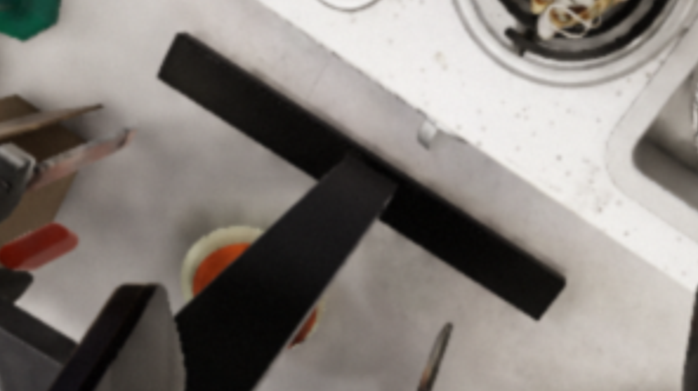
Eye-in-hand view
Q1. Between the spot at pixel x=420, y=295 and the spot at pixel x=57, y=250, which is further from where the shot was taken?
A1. It would be the spot at pixel x=420, y=295.

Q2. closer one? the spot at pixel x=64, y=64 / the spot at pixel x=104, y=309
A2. The spot at pixel x=104, y=309 is closer to the camera.

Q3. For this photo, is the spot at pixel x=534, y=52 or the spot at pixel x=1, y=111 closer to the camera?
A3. The spot at pixel x=534, y=52 is nearer the lens.

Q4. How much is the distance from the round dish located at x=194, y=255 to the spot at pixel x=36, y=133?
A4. Around 26.2cm, point to point.

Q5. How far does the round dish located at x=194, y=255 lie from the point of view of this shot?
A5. About 111.4cm.

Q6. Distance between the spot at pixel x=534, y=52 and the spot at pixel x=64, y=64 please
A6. It's about 88.6cm.

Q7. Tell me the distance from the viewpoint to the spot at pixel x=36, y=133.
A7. Around 111.0cm.

